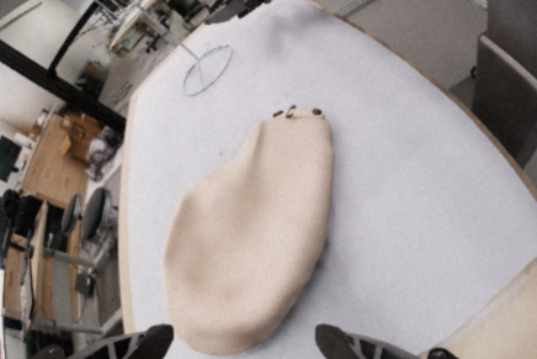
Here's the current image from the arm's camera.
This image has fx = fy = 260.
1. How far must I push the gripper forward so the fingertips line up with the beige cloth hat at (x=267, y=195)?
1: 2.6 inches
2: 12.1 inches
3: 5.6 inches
3: 5.6 inches
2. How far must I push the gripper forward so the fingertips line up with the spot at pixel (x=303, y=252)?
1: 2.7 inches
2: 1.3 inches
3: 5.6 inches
1: 2.7 inches
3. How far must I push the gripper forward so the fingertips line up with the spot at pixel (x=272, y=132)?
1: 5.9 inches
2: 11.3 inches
1: 5.9 inches
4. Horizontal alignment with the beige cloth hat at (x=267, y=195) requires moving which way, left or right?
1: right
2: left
1: right
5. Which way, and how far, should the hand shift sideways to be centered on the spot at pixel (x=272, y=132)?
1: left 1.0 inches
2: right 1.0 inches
2: right 1.0 inches
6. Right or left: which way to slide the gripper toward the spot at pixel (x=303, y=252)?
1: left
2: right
2: right
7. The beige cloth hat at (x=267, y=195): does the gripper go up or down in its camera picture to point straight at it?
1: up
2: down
1: up
